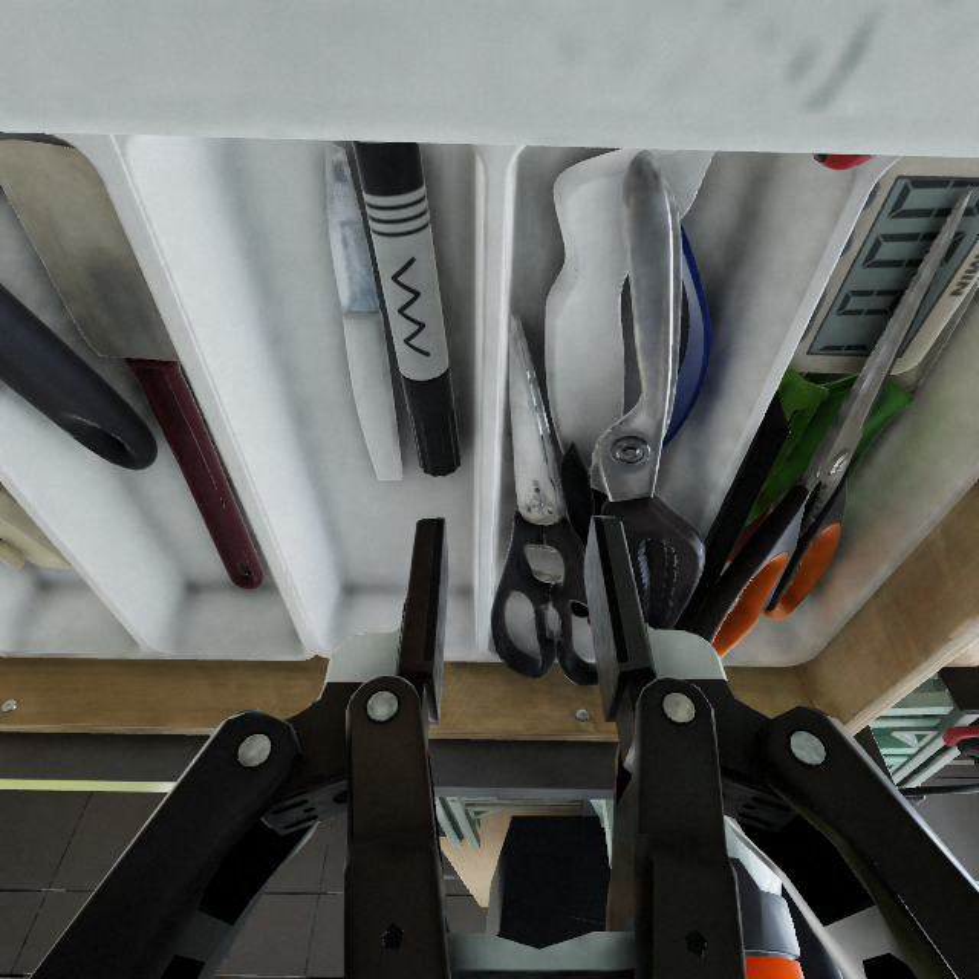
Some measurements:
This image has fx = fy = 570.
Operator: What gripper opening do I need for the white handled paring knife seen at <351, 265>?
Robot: 14 millimeters
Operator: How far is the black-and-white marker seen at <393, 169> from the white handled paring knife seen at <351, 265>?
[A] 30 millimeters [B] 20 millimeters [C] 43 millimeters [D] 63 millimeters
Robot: C
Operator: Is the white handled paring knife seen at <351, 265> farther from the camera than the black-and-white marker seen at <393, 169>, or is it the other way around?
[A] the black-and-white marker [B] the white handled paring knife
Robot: B
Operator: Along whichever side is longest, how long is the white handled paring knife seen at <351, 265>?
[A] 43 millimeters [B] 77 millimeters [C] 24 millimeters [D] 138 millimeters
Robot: D
